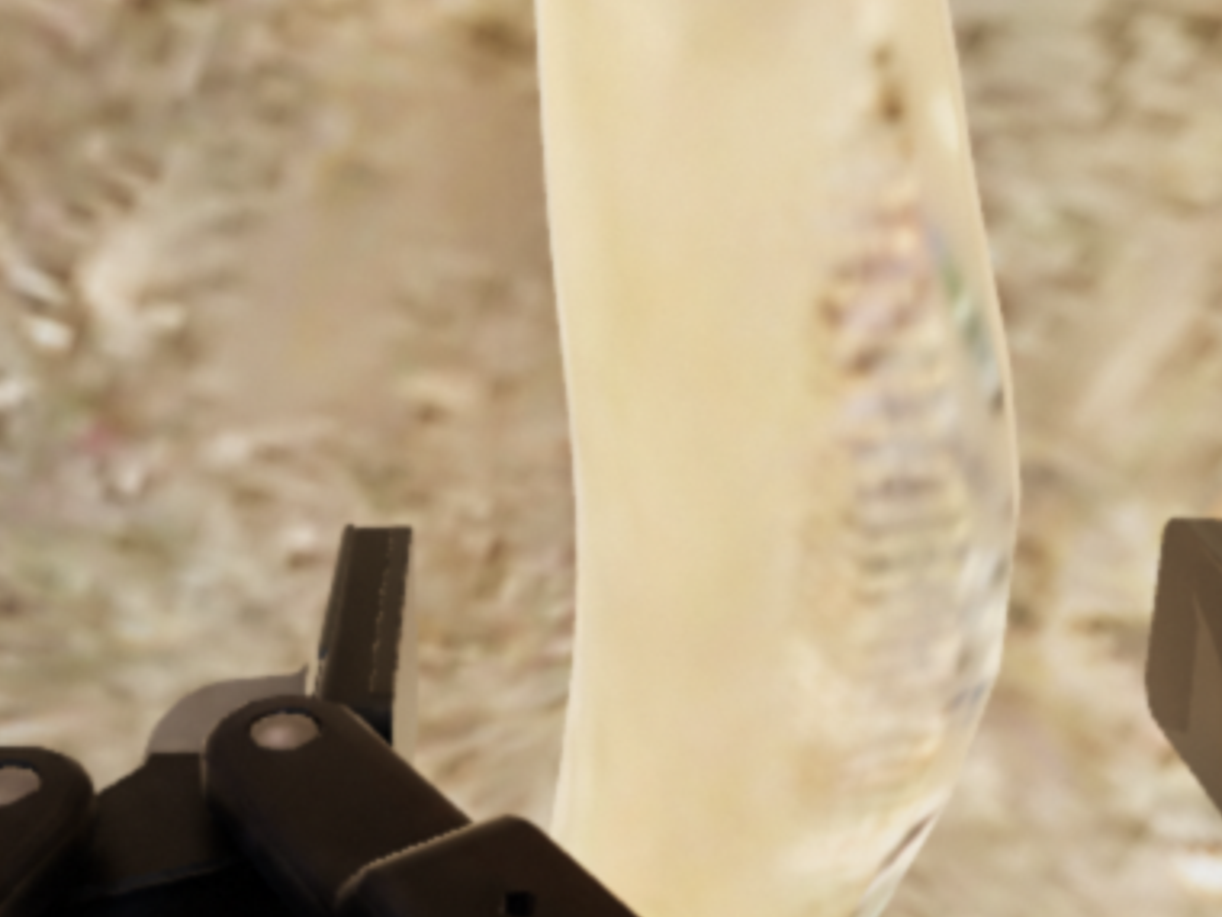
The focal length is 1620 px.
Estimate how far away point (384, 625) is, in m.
0.135
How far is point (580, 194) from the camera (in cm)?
15.0
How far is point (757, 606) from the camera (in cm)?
15.1
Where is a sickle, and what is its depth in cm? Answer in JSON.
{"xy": [750, 809], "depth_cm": 15.9}
